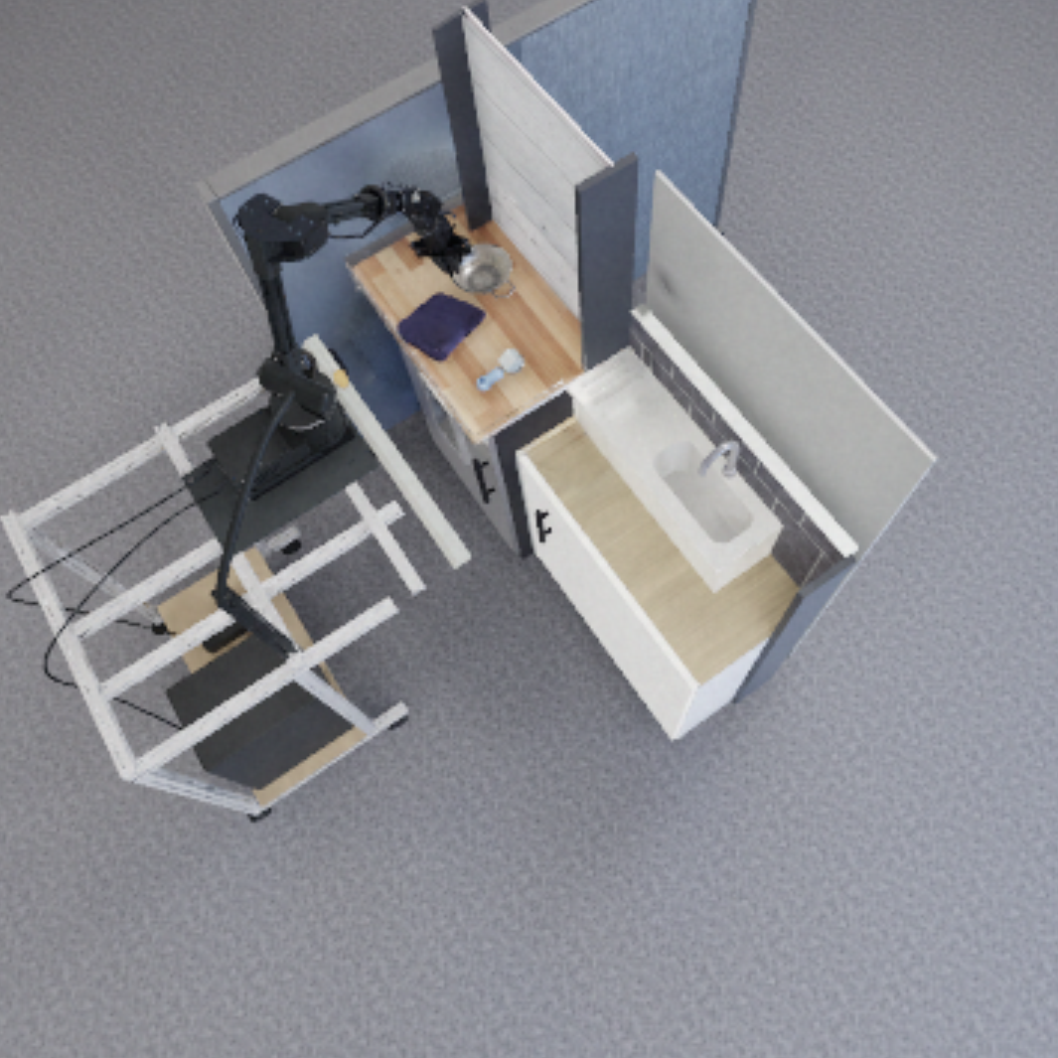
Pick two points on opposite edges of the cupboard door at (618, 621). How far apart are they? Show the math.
Real span ~ 46.5 cm
Endpoints: (524, 492), (685, 712)
Span in pixels = sqrt((685 - 524)**2 + (712 - 492)**2) = 273 px
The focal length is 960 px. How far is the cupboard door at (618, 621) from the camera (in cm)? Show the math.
Depth = focal length * real span / span in pixels = 960 * 46.5 / 273 = 163.5 cm
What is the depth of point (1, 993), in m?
1.719
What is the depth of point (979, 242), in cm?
227.0
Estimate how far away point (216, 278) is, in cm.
234.2
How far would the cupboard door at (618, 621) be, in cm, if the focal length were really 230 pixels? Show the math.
Depth = focal length * real span / span in pixels = 230 * 46.5 / 273 = 39.2 cm
